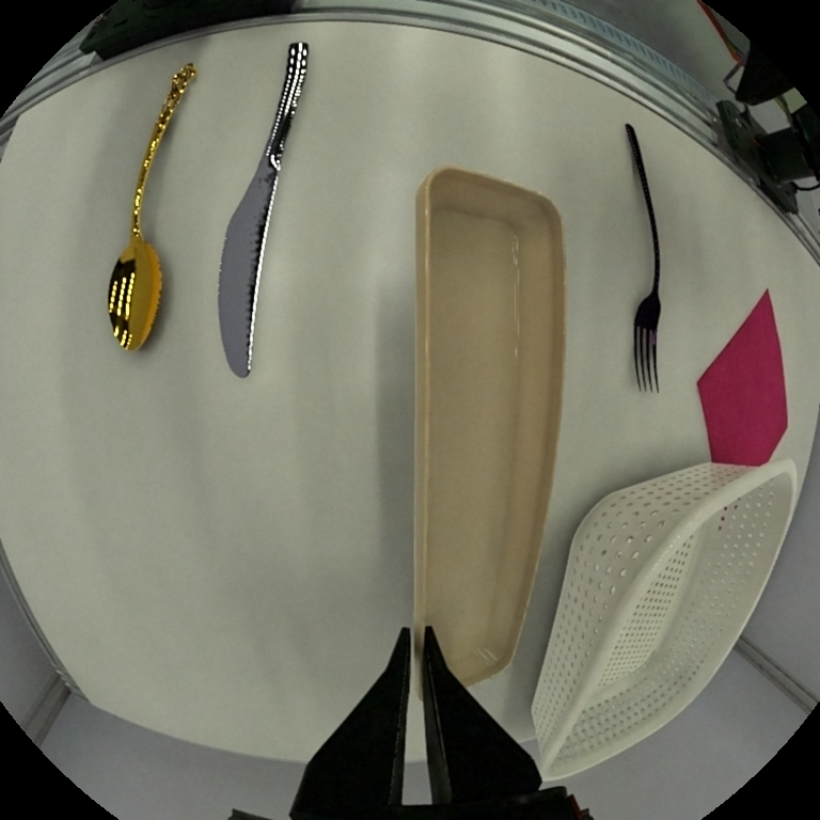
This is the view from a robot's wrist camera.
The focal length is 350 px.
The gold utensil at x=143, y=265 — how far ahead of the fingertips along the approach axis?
Roughly 2.4 centimetres
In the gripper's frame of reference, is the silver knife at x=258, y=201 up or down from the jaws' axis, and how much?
Up by 21.1 centimetres
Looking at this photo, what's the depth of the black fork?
Roughly 19.0 centimetres
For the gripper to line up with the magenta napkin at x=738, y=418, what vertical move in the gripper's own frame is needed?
Up by 9.3 centimetres
